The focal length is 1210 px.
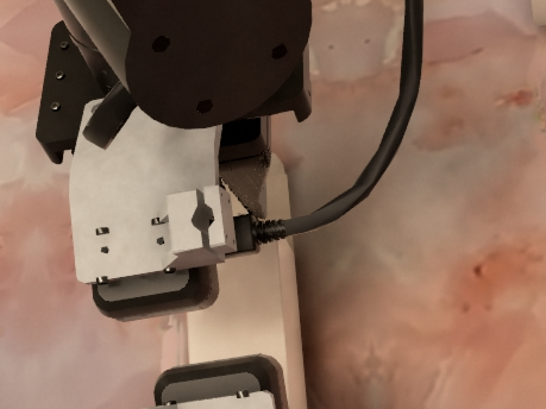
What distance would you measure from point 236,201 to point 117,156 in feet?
0.480

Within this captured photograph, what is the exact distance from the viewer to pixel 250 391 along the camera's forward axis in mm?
389

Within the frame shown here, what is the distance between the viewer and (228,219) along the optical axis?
0.389m

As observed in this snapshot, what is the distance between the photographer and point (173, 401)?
1.264ft

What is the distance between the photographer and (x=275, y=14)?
1.093 ft

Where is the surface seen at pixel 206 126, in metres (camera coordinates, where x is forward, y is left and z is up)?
(0.347, 0.019, 0.022)

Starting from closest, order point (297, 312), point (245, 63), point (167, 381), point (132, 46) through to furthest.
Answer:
point (132, 46) < point (245, 63) < point (167, 381) < point (297, 312)

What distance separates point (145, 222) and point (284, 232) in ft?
0.155

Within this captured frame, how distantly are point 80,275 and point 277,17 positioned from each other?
12.7cm

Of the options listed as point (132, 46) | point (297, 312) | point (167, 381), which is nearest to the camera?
point (132, 46)

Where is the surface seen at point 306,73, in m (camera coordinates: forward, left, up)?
(0.439, -0.012, 0.047)

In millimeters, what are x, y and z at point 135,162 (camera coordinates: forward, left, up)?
(416, 47, 14)

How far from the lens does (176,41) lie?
322mm

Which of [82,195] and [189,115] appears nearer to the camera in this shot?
[189,115]

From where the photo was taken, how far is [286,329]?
1.621 feet

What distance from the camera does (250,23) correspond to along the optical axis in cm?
33.1

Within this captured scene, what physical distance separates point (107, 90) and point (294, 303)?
0.138m

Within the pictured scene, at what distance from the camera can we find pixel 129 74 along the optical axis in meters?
0.322

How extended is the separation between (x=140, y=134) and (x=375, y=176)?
0.083 m

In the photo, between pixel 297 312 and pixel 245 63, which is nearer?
pixel 245 63

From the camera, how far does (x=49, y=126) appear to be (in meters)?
0.450

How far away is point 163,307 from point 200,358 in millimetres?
80

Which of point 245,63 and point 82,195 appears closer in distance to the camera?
point 245,63
